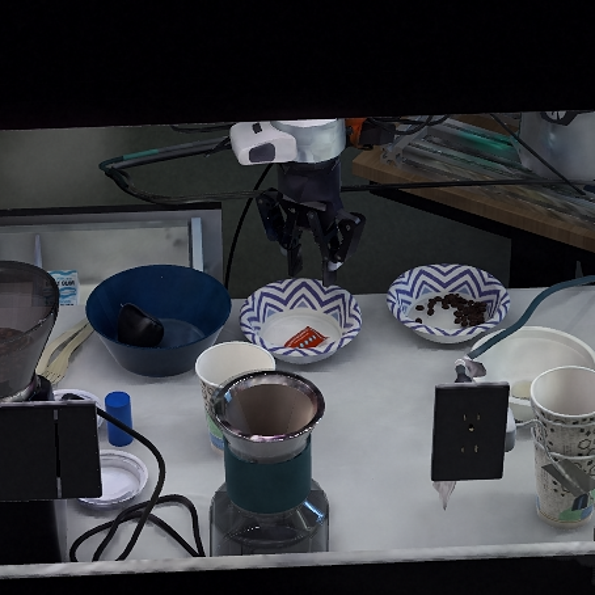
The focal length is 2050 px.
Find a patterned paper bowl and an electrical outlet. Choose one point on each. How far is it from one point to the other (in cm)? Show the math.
Patterned paper bowl: pixel (268, 329), depth ≈ 253.1 cm
Electrical outlet: pixel (494, 420), depth ≈ 194.1 cm
Offset in the image plane ≈ 23.0 cm
Depth offset = 253.1 - 194.1 = 59.0 cm
Total distance = √(offset in the image plane² + depth offset²) = √(23.0² + 59.0²) = 63.3 cm
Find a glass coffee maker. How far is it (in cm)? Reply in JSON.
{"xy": [288, 498], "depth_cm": 204.7}
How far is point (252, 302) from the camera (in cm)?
251.5
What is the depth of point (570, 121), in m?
2.85
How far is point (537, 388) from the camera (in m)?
2.18
